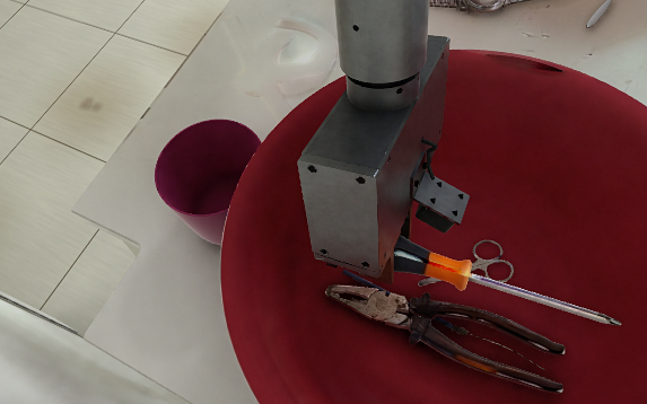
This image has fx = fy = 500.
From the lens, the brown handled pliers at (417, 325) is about 43.2 centimetres away.
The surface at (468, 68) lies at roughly 43.2 centimetres from the camera.
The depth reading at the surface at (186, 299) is 48.5 centimetres.
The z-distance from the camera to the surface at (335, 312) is 46.5 centimetres.
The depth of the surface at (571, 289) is 45.1 centimetres.
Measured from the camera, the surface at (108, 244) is 133.5 centimetres away.
